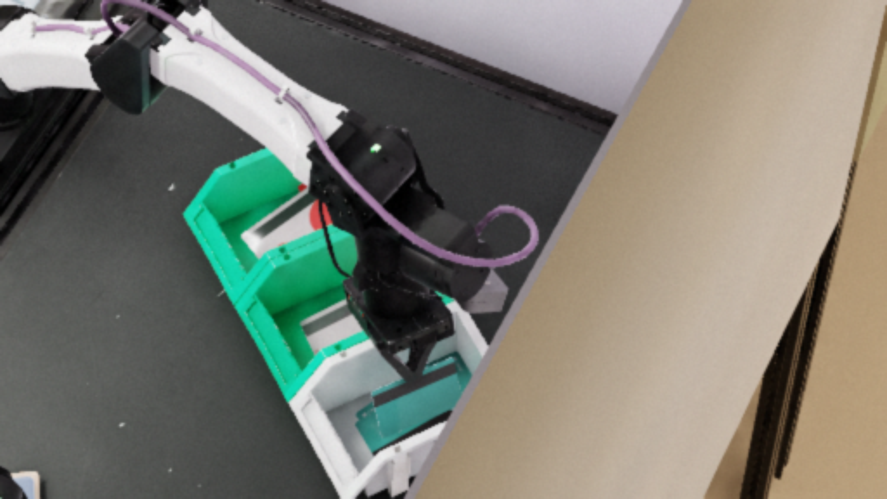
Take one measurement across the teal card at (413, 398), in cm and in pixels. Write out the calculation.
Actual size ≈ 8.6 cm
Edges: (376, 415), (458, 380)
Apparent size = √((458 − 376)² + (415 − 380)²) = 89 px
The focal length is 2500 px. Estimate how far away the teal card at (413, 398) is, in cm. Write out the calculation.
Depth = focal length × actual size / apparent size = 2500 × 8.6 / 89 = 241.6 cm
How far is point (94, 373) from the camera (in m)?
2.39
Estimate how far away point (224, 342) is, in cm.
241.2
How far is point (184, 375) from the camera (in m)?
2.39
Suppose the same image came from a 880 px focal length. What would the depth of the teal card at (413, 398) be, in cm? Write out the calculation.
Depth = focal length × actual size / apparent size = 880 × 8.6 / 89 = 85.0 cm
